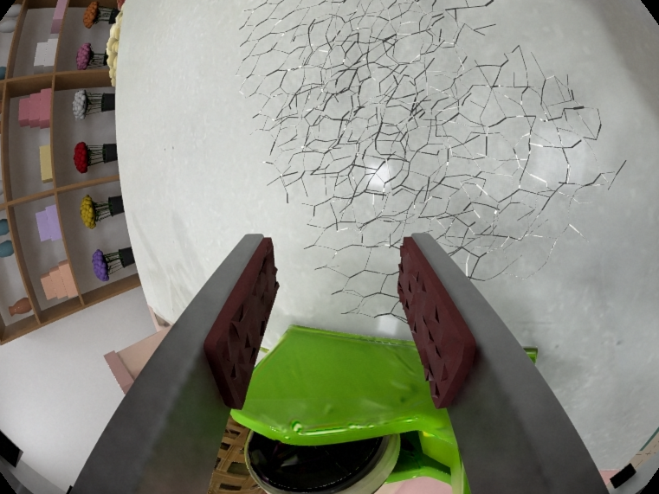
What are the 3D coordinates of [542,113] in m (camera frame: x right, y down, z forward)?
(0.091, -0.057, 0.082)

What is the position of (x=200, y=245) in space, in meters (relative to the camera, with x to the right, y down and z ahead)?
(-0.128, -0.002, 0.252)

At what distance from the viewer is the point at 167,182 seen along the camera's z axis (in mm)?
264

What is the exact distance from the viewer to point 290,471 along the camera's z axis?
0.10 meters

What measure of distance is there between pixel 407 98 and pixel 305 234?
101 millimetres

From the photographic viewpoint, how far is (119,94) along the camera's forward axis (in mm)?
322

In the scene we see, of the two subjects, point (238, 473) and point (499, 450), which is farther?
point (238, 473)

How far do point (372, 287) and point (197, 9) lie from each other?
11.62 inches

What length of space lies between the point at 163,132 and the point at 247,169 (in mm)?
156

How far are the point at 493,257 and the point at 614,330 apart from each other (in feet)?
0.28

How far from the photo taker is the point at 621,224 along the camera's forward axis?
7.2 cm

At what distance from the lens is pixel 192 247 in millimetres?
263

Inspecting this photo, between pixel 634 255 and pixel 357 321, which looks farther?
pixel 357 321

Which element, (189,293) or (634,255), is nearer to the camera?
(634,255)

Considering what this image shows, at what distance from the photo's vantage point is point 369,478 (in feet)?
0.29

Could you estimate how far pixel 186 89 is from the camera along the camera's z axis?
0.21 metres

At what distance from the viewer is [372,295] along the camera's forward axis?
0.515 ft
